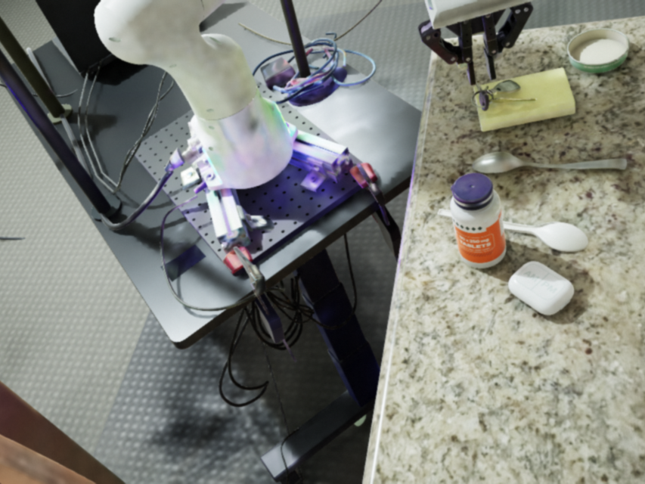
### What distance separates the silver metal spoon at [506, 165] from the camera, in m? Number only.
0.856

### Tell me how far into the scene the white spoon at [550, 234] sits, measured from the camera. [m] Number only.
0.773

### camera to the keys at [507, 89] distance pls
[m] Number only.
0.911

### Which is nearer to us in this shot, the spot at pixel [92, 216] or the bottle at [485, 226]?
bottle at [485, 226]

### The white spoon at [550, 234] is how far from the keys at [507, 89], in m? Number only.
0.230

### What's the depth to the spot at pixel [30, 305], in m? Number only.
2.357

